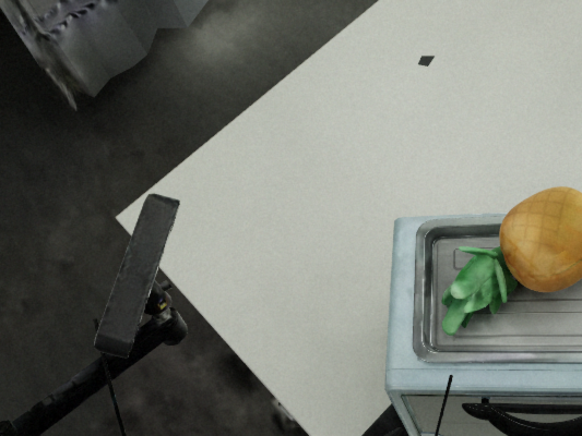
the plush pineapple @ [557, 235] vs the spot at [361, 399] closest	The plush pineapple @ [557, 235]
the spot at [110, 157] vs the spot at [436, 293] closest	The spot at [436, 293]
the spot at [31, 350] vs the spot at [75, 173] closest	The spot at [31, 350]
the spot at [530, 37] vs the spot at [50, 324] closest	The spot at [530, 37]
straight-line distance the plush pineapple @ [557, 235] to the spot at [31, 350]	1.69 metres
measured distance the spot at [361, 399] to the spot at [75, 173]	1.65 metres
